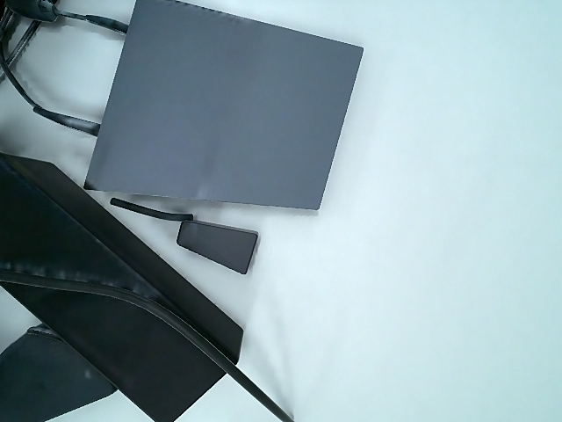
the small computer at pixel (285, 105) range from camera:
17.6 cm
the small computer at pixel (285, 105)–the black box at pixel (219, 242) distance:
11.6 cm
the black box at pixel (219, 242) z-depth:
17.7 cm
distance from the point at (129, 76) to the point at (188, 382):
21.9 cm
the point at (107, 111) range from camera:
16.8 cm
